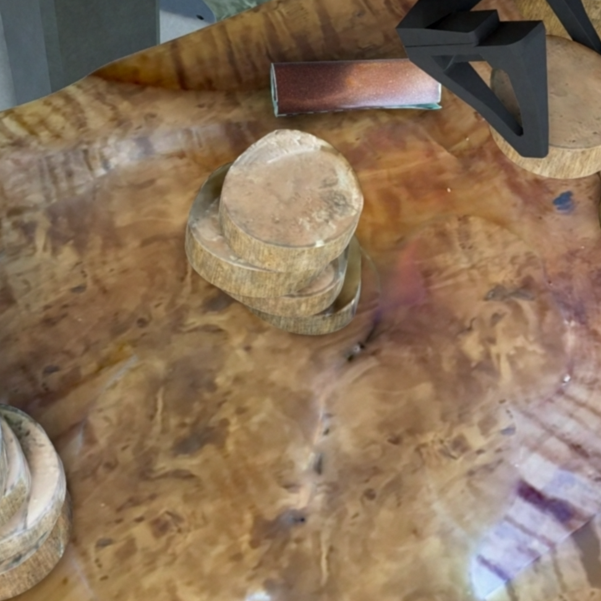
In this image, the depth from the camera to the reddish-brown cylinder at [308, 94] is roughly 68 cm.
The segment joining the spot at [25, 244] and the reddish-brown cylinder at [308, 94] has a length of 19 cm.
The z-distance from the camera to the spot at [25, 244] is 63 cm.
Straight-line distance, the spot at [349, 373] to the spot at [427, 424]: 5 cm.
